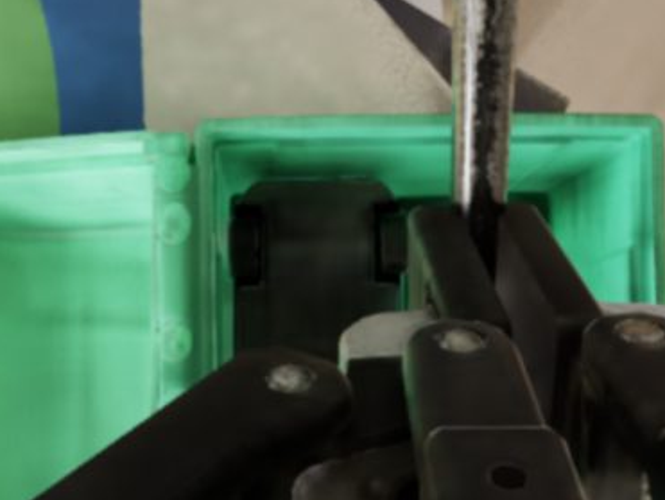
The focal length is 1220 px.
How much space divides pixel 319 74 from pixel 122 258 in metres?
0.061

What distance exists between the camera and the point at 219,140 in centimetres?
20.1

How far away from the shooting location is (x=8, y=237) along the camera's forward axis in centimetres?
24.6

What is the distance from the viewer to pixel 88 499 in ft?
0.339

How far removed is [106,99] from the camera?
10.08 inches

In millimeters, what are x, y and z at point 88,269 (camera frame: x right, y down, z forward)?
(-49, 4, 240)

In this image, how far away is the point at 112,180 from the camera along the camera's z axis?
0.216 meters

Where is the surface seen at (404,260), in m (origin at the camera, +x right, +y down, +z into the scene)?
(0.013, 0.002, 0.220)

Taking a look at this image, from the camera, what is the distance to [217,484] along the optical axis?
0.353ft

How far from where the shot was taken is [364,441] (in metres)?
0.121

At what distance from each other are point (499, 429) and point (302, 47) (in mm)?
169

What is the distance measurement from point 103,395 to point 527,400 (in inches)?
5.35

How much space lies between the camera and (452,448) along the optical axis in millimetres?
103

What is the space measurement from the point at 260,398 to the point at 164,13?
15.7 centimetres

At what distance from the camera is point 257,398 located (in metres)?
0.118

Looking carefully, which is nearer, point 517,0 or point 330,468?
point 330,468

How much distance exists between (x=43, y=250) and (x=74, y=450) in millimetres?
41

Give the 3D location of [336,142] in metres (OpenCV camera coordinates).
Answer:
(0.001, -0.018, 0.203)
